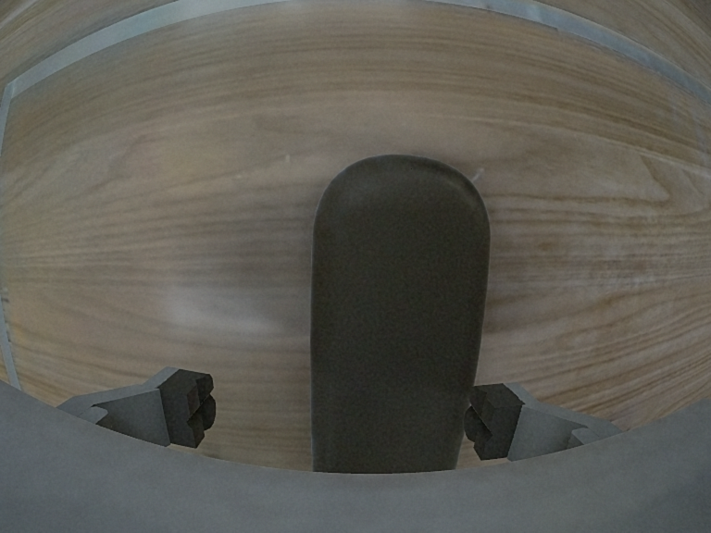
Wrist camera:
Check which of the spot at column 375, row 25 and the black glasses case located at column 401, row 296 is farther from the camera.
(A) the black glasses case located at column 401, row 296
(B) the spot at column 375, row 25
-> (B)
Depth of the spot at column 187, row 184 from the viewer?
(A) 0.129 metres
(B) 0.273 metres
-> (A)
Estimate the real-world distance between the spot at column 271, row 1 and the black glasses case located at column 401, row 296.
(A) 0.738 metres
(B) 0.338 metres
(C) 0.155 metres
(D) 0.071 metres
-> (C)
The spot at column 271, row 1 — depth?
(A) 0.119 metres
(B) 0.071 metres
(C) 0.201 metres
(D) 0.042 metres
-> (A)
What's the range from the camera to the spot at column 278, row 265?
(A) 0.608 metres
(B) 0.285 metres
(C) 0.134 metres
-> (C)
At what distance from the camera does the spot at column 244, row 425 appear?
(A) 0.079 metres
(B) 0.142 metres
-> (B)
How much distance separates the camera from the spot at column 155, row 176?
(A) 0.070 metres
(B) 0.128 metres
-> (B)
